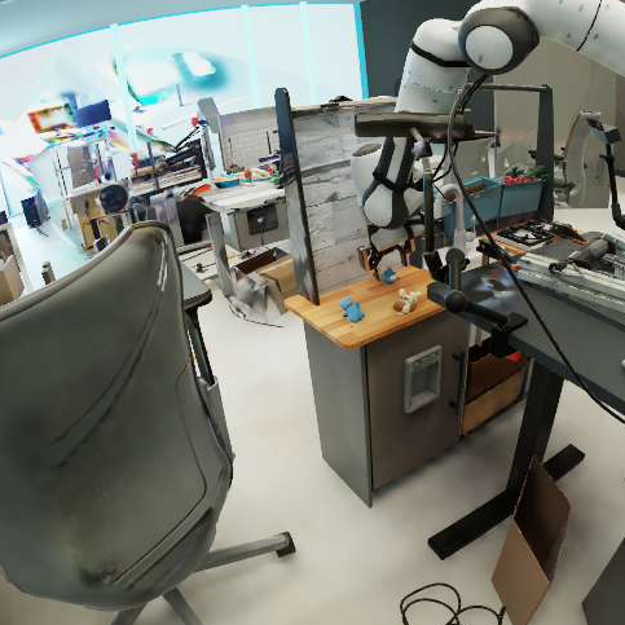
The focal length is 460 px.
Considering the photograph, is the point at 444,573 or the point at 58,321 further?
the point at 444,573

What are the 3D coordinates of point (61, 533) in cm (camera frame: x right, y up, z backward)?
(-37.4, -31.8, -55.7)

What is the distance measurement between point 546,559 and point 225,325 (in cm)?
183.5

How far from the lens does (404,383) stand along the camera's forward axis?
3.624ft

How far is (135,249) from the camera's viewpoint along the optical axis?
477 millimetres

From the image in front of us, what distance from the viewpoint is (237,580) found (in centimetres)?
106.2

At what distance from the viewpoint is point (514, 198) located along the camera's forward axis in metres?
1.438

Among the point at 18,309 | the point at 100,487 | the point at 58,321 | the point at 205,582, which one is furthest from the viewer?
the point at 205,582

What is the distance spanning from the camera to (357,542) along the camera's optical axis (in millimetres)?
1137

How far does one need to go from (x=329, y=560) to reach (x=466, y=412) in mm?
598

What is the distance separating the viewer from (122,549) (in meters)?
0.607

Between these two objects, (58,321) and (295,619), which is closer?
(58,321)

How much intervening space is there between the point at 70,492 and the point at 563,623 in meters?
1.094

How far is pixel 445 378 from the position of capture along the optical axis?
118.2cm

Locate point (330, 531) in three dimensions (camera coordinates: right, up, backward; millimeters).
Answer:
(49, -605, -1183)

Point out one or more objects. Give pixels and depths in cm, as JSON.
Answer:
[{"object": "teal planter bin", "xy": [522, 199], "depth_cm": 146.5}, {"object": "chair", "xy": [69, 431], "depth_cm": 51.2}, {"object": "gray-brown cabinet", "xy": [396, 364], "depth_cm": 106.5}]

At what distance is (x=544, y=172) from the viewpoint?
4.685 feet

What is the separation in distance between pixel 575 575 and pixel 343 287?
0.984m
